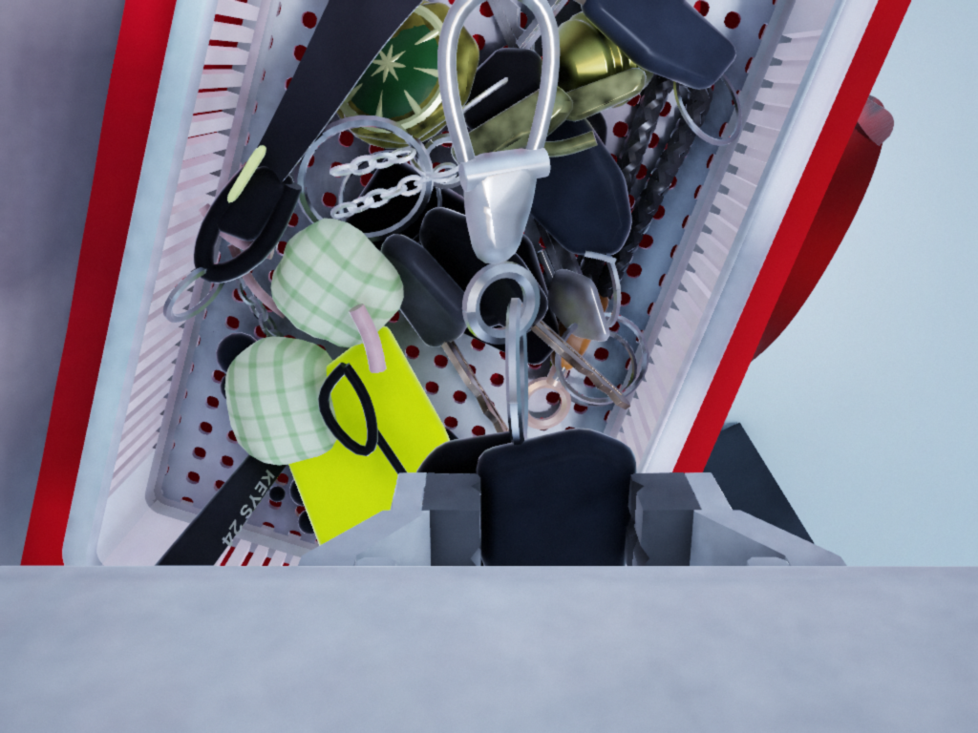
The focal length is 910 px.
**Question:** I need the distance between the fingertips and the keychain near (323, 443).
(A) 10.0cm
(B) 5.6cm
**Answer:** A

